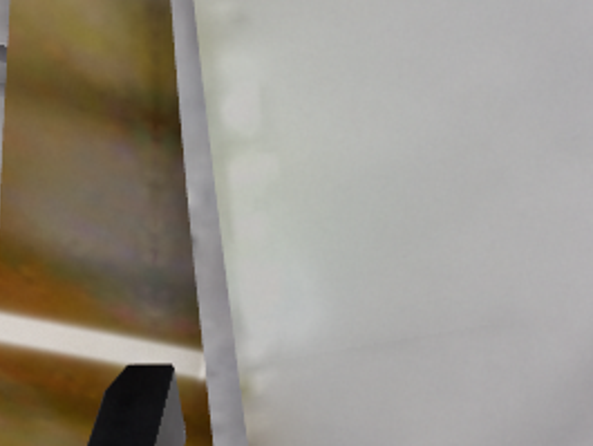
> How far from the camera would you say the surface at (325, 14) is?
109 millimeters
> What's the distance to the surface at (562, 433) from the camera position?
169 millimeters
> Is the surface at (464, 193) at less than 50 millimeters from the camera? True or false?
false
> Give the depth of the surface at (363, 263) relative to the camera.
138 millimeters
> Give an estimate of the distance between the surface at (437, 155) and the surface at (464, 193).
9 millimeters
